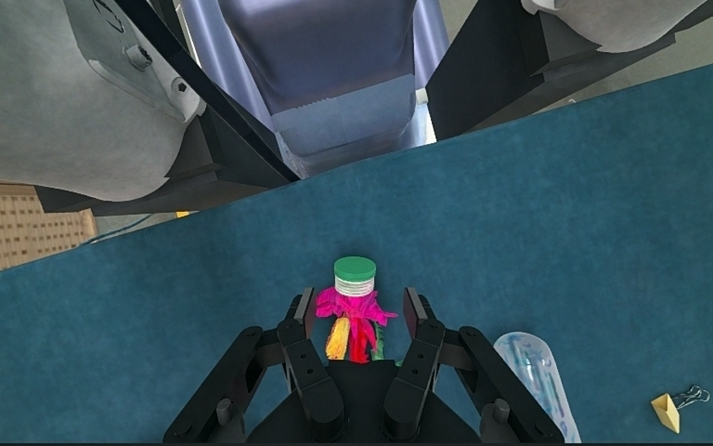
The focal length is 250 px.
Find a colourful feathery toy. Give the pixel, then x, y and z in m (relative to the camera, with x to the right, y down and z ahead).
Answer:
(353, 296), at (-0.003, 0.071, 0.241)

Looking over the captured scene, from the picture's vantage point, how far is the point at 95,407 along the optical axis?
11.21 inches

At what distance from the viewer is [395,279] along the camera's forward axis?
276 millimetres

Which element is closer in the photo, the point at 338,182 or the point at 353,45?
the point at 338,182

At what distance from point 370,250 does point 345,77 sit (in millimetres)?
272

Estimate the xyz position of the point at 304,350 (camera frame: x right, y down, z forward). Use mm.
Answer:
(-24, 58, 114)

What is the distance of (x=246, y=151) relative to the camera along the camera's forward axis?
1.225 feet

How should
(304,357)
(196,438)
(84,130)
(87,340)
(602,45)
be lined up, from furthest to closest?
(87,340), (602,45), (84,130), (304,357), (196,438)

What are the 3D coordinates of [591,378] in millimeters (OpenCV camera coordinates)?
(270, 179, 287)

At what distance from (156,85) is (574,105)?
1.325ft

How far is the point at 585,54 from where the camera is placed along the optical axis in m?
0.24

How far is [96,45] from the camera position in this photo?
167mm

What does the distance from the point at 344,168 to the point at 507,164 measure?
173mm

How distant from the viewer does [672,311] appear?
11.09 inches

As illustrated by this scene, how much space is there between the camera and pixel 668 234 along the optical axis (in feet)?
0.90

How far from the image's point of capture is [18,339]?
0.909 ft

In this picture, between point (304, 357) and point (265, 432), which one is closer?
point (265, 432)

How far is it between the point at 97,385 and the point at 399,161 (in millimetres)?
420

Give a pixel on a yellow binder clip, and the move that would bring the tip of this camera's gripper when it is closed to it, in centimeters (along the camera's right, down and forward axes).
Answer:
(667, 416), offset (34.3, 16.0, 9.5)
